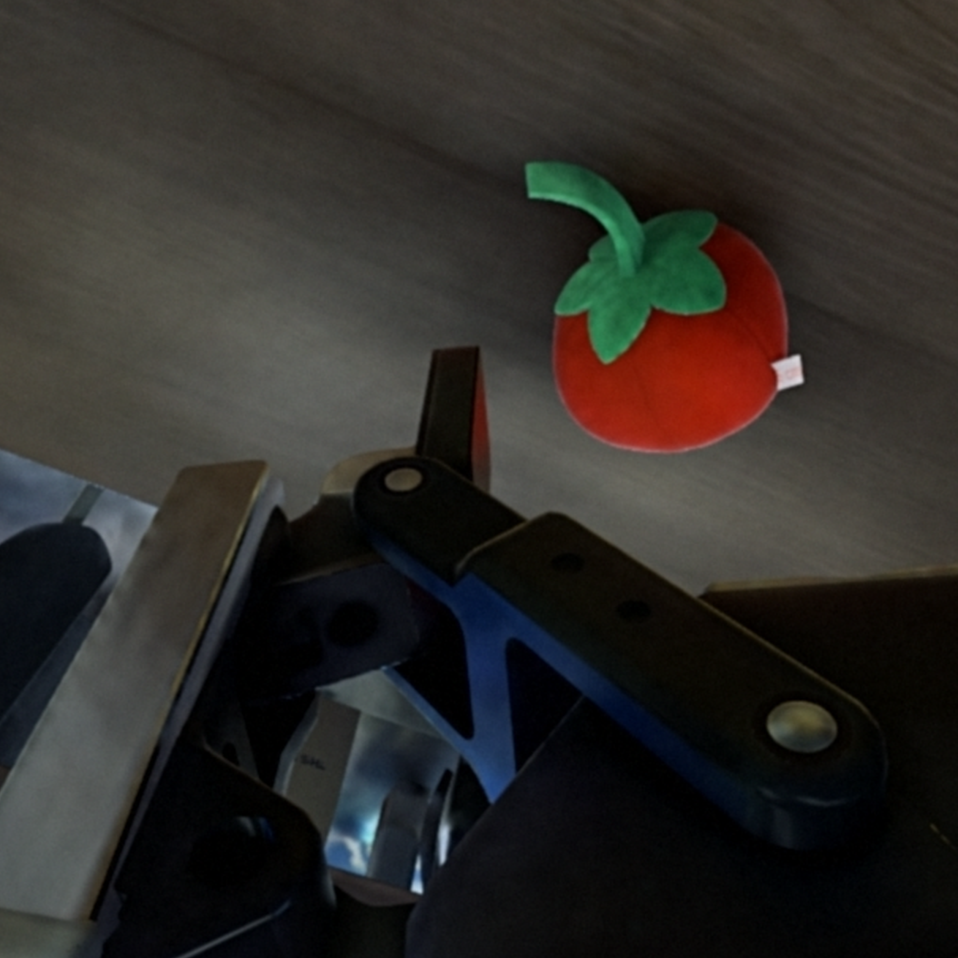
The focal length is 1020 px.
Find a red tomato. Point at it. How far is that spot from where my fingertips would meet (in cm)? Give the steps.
Where the fingertips would meet: pixel (716, 355), depth ≈ 17.2 cm
Red tomato: pixel (705, 323), depth ≈ 20.5 cm
Ahead = object depth - fingertip depth = 20.5 - 17.2 = 3.3 cm
Right of the fingertips ≈ 0.3 cm
Down from the fingertips ≈ -0.7 cm
Total distance = √(ahead² + right² + down²) = √(3.3² + 0.3² + (-0.7)²) = 3.4 cm
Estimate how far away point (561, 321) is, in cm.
22.5
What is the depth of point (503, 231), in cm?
24.6
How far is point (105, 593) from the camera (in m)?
1.435
